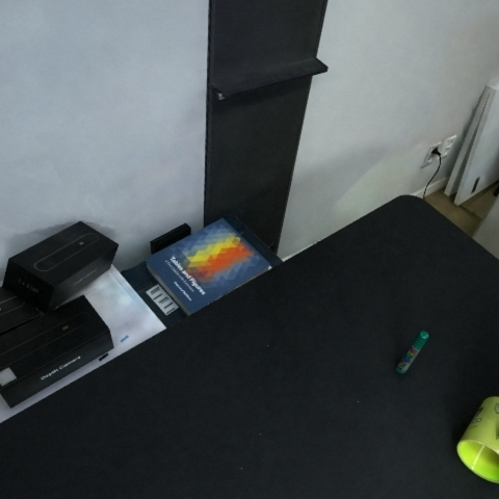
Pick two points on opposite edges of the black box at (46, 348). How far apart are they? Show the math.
Physical span ~ 12.2 cm
Edges: (31, 321), (63, 377)
Span in the image = sqrt((63 - 31)**2 + (377 - 321)**2) = 64 px
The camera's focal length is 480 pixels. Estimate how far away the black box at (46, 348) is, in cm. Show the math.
Distance = focal length * physical span / span in the image = 480 * 12.2 / 64 = 91.5 cm
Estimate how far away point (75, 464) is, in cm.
65.7
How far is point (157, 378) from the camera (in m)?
0.76
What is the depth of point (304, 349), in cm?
83.7
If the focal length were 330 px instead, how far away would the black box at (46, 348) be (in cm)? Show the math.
Distance = focal length * physical span / span in the image = 330 * 12.2 / 64 = 62.9 cm
